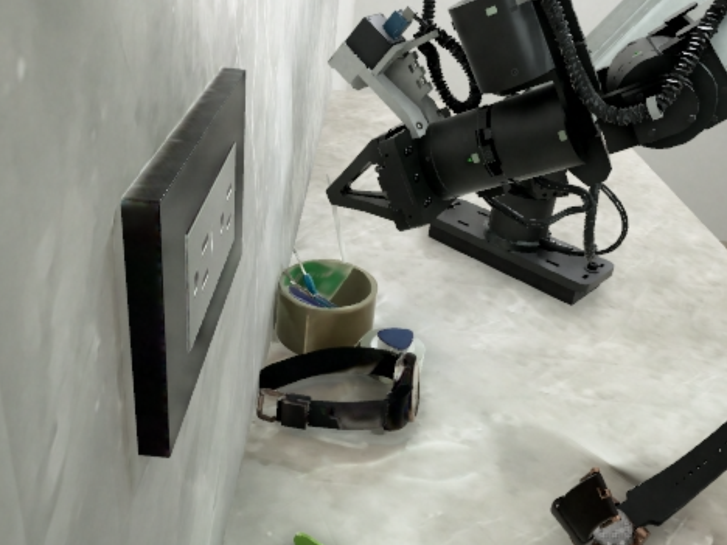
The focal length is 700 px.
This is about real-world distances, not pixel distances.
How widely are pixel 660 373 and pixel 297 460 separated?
32.8 centimetres

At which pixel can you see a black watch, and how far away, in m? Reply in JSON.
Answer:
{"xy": [313, 365], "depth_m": 0.540}

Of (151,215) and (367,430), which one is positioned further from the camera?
(367,430)

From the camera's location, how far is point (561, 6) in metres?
0.398

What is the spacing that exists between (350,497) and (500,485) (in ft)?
0.337

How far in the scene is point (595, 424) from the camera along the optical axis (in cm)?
53.6

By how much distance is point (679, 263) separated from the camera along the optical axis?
791 mm

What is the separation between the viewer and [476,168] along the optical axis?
1.527 feet

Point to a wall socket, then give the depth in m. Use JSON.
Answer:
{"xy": [170, 323], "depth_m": 0.184}

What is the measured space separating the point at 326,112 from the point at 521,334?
640 mm

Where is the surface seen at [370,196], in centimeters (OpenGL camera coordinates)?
(0.5, 6.1, -54.9)

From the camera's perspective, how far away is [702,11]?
0.407m

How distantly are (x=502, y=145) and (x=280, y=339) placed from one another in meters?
0.250

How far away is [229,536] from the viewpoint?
1.365ft

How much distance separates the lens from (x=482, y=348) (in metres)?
0.607

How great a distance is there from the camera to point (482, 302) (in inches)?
26.52

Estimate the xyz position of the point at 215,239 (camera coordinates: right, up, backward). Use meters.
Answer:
(-0.049, 0.011, -0.230)

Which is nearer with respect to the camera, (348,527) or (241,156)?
(241,156)

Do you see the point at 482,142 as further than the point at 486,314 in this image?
No
